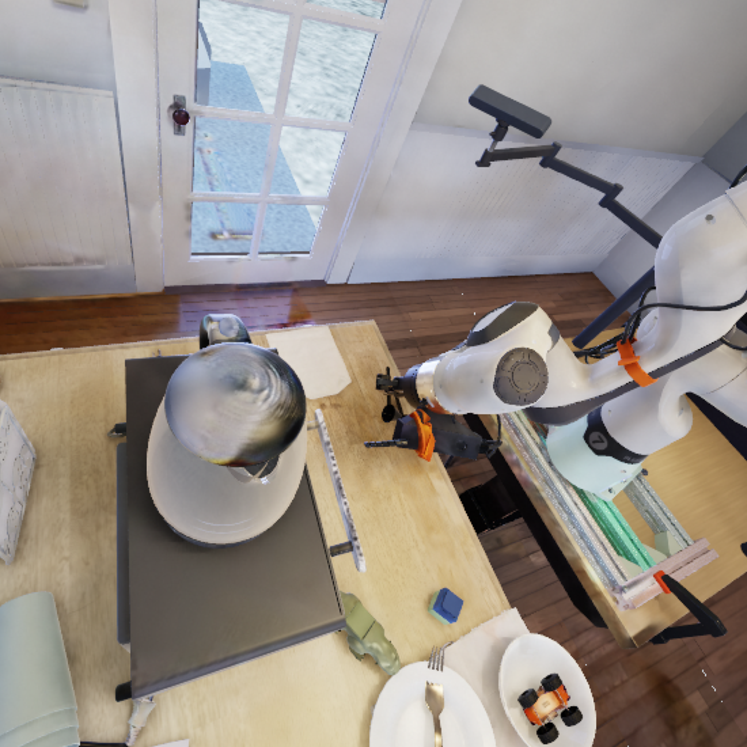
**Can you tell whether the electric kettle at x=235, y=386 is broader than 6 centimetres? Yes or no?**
yes

